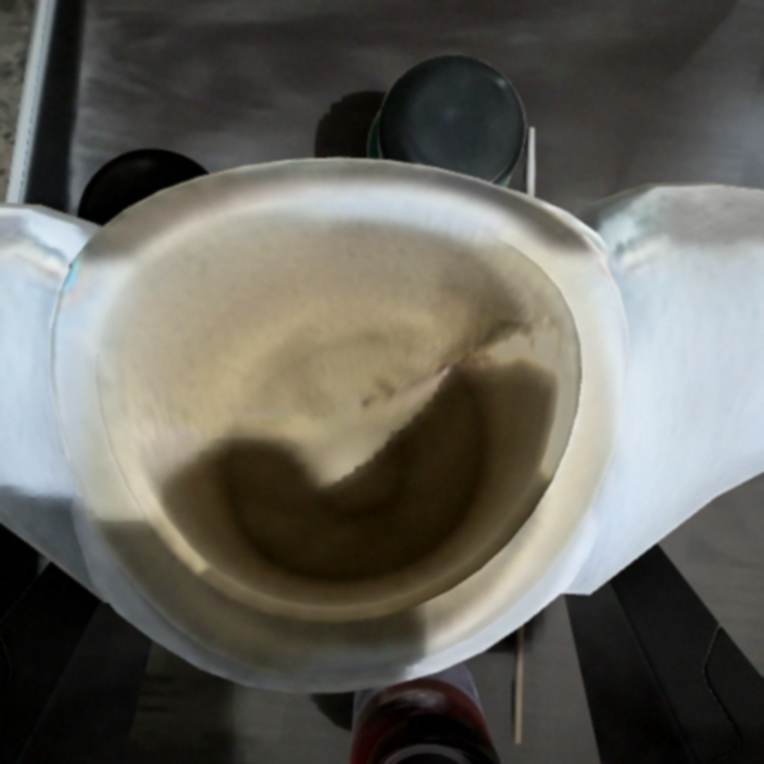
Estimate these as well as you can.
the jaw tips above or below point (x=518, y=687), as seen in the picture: above
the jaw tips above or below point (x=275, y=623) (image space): above
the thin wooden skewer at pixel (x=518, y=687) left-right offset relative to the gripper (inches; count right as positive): 1.7
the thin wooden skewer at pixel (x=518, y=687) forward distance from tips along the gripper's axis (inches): 0.8
